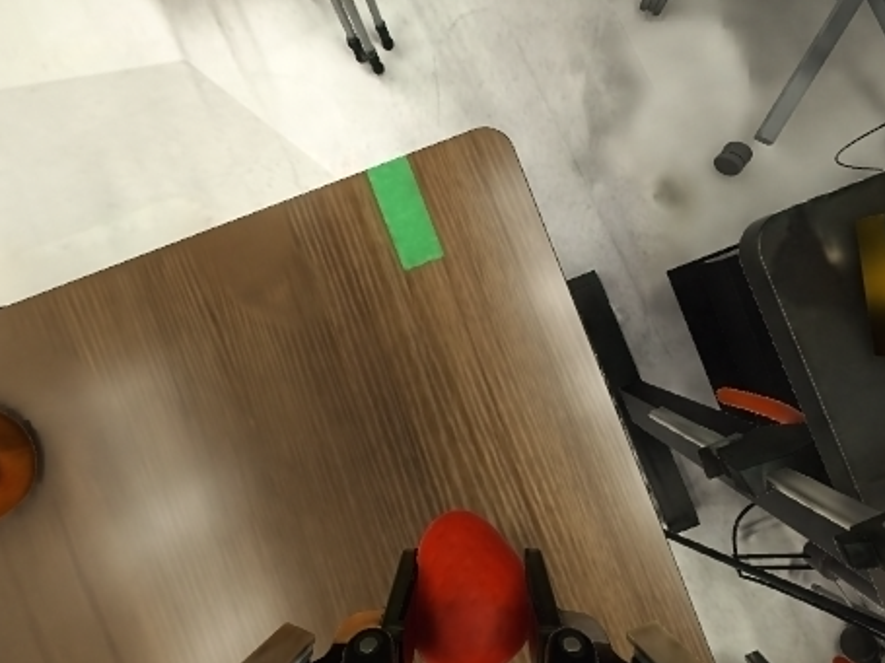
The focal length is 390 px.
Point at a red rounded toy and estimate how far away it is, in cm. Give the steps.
Location: (463, 562)
Endpoints: (416, 596), (527, 596)
Size in the image = 527 - 416 = 111 px
True size ≈ 3.4 cm
Distance = focal length · true size / size in the image = 390 · 3.4 / 111 = 11.9 cm
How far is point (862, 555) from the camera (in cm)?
18.2
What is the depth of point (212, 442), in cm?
21.4
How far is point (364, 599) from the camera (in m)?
0.21
